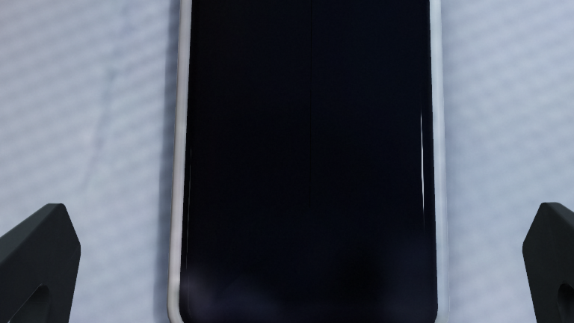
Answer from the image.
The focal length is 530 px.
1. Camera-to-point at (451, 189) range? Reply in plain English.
It's roughly 6.5 in from the lens.
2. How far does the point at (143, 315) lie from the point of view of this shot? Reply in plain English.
The camera is 6.3 in from the point at (143, 315).
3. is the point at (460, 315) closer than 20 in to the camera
yes
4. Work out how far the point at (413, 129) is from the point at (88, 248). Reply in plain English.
My estimate is 4.1 in.
